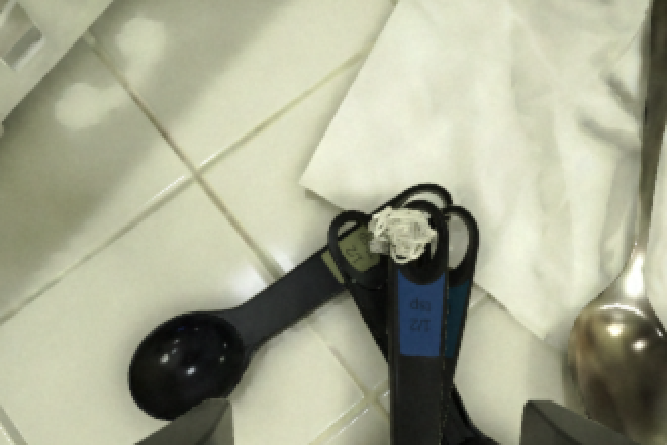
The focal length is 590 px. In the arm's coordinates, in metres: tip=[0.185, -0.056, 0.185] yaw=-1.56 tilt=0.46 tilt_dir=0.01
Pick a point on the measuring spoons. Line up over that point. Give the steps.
Measuring spoons: pixel (188, 361)
Where the gripper would land: (355, 400)
Error right in the image ~ -0.062 m
Error up in the image ~ 0.015 m
Image right, in the arm's axes = (cos(yaw), sin(yaw)) = (cos(-1.56), sin(-1.56)) = (0.011, -1.000)
Image up, in the arm's axes = (-sin(yaw), cos(yaw)) = (1.000, 0.011)
Move = error right * image right + error up * image up = -0.062 * (0.011, -1.000) + 0.015 * (1.000, 0.011) = (0.014, 0.062) m
Goal = tip + move = (0.185, -0.056) + (0.014, 0.062) = (0.199, 0.006) m
Distance to move = sqrt(0.014**2 + 0.062**2) = 0.064 m
Lined up before the move (within 0.02 m)? 0.064 >= 0.02, so no
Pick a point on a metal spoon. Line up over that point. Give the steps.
Metal spoon: pixel (619, 371)
Where the gripper would land: (355, 400)
Error right in the image ~ 0.097 m
Error up in the image ~ 0.011 m
Image right, in the arm's axes = (cos(yaw), sin(yaw)) = (cos(-1.56), sin(-1.56)) = (0.011, -1.000)
Image up, in the arm's axes = (-sin(yaw), cos(yaw)) = (1.000, 0.011)
Move = error right * image right + error up * image up = 0.097 * (0.011, -1.000) + 0.011 * (1.000, 0.011) = (0.012, -0.097) m
Goal = tip + move = (0.185, -0.056) + (0.012, -0.097) = (0.197, -0.153) m
Distance to move = sqrt(0.012**2 + (-0.097)**2) = 0.098 m
Lined up before the move (within 0.02 m)? 0.098 >= 0.02, so no
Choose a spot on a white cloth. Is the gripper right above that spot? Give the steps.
White cloth: pixel (506, 31)
Where the gripper would land: (355, 400)
Error right in the image ~ 0.063 m
Error up in the image ~ 0.146 m
Image right, in the arm's axes = (cos(yaw), sin(yaw)) = (cos(-1.56), sin(-1.56)) = (0.011, -1.000)
Image up, in the arm's axes = (-sin(yaw), cos(yaw)) = (1.000, 0.011)
Move = error right * image right + error up * image up = 0.063 * (0.011, -1.000) + 0.146 * (1.000, 0.011) = (0.147, -0.061) m
Goal = tip + move = (0.185, -0.056) + (0.147, -0.061) = (0.332, -0.117) m
Distance to move = sqrt(0.147**2 + (-0.061)**2) = 0.159 m
Lined up (within 0.02 m)? 0.159 >= 0.02, so no
